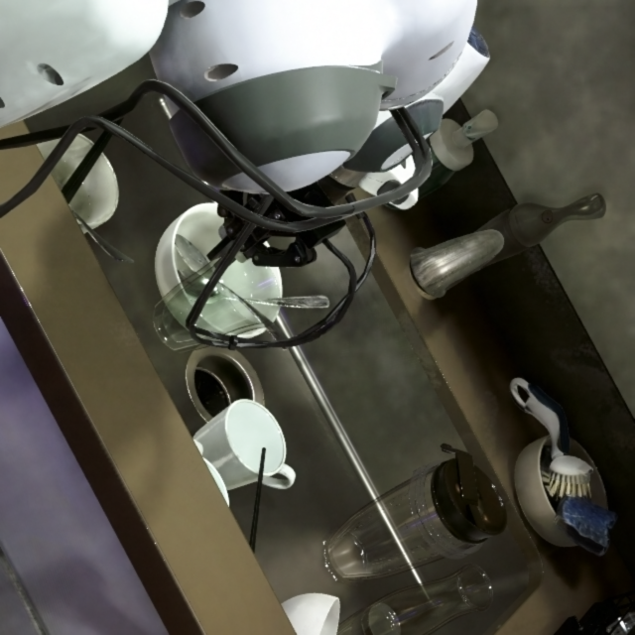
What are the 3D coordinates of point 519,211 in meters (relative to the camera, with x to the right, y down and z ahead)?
(0.219, -0.115, 1.356)

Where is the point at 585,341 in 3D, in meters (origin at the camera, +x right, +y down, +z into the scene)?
(0.317, 0.029, 1.475)

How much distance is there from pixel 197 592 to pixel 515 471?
50.3 centimetres

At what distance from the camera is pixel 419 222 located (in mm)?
1508

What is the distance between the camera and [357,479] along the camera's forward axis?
4.998 feet

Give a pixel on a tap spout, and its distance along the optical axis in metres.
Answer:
(438, 258), 1.196 metres

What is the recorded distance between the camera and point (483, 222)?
4.943 feet

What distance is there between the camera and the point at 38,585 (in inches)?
45.66

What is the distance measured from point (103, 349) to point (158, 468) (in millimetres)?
113

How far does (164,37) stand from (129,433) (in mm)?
523

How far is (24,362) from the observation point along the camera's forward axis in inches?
42.61

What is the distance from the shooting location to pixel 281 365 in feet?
4.98

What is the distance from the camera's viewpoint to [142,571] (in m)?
1.06

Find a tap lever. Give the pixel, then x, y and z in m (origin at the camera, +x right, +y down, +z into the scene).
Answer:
[539, 216], at (0.239, -0.108, 1.345)

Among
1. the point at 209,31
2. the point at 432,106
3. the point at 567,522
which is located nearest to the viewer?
the point at 209,31

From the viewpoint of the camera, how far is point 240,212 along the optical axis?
23.96 inches

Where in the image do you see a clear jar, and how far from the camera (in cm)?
(423, 539), 133.2 cm

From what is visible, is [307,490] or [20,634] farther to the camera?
[307,490]

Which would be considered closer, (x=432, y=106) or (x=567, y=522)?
(x=432, y=106)

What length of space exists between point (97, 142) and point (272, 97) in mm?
768
